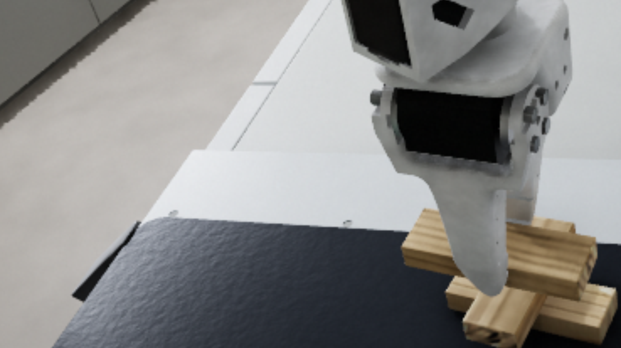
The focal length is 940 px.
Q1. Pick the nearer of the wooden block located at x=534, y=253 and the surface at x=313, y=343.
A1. wooden block located at x=534, y=253

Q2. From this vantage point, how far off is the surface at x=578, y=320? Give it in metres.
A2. 0.358

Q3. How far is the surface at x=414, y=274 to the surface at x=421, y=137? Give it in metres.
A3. 0.146

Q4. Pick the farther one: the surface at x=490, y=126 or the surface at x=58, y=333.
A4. surface at x=58, y=333

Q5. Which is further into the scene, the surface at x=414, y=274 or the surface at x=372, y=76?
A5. surface at x=372, y=76

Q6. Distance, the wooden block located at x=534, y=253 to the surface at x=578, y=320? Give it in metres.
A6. 0.048

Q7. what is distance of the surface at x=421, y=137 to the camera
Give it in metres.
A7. 0.280

